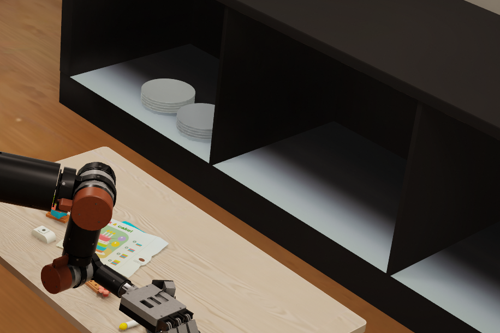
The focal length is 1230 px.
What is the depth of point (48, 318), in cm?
422.0
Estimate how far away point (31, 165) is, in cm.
261.6
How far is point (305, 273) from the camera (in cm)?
460.7
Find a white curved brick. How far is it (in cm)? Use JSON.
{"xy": [48, 235], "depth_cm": 329.9}
